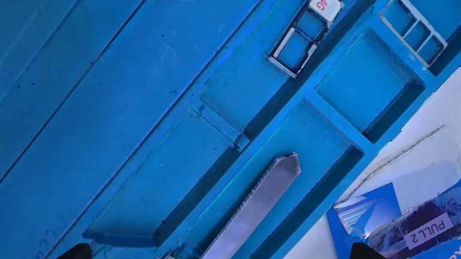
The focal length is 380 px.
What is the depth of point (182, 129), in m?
0.168
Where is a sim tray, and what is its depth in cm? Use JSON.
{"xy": [318, 8], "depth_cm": 16.0}
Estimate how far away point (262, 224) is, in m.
0.186
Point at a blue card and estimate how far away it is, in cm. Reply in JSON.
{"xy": [354, 223], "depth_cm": 19.4}
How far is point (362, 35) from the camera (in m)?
0.169
